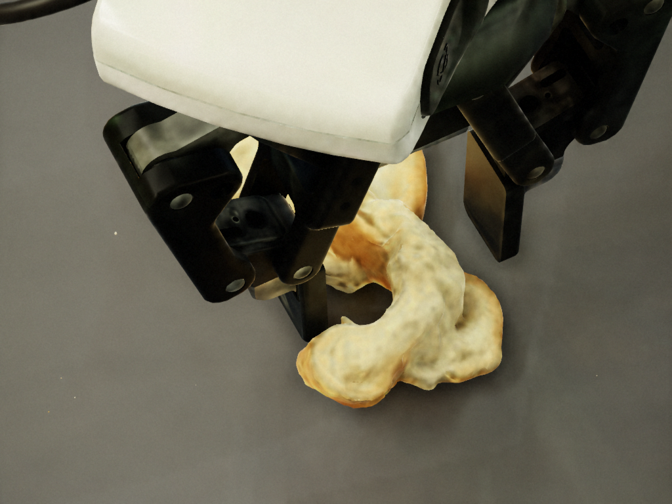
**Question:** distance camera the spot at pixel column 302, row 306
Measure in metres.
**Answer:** about 0.623 meters

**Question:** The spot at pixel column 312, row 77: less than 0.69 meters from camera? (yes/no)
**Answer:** yes

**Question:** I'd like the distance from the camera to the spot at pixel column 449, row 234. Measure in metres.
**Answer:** about 0.671 meters

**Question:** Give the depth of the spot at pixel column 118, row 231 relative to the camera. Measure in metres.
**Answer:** about 0.674 meters

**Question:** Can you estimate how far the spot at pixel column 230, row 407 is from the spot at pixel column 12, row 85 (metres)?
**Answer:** about 0.126 meters

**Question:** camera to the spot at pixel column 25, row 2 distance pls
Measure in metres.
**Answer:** about 0.499 meters

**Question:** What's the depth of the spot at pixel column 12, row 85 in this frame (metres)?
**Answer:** about 0.701 meters

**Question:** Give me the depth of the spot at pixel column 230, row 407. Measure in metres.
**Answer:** about 0.644 meters

